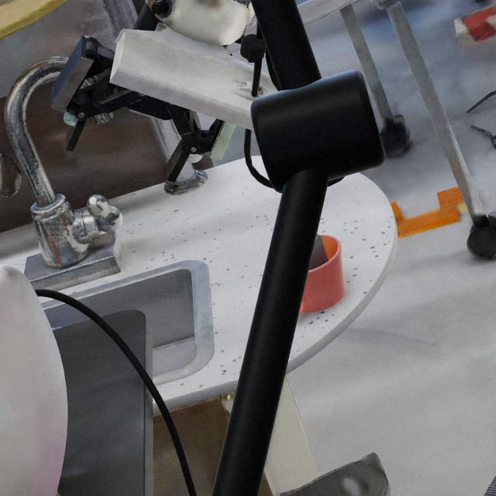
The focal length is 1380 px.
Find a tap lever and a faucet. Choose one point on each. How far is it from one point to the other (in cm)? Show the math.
Tap lever: at (102, 216), depth ≈ 120.3 cm
Faucet: at (24, 93), depth ≈ 119.1 cm
Gap across the image ≈ 12.5 cm
Depth gap = 120.3 - 119.1 = 1.2 cm
Total distance = sqrt(gap across the image^2 + depth gap^2) = sqrt(12.5^2 + 1.2^2) = 12.6 cm
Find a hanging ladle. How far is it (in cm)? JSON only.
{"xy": [6, 181], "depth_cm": 131.3}
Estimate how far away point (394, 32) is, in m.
3.037
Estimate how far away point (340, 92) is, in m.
0.505
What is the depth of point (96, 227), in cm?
123.9
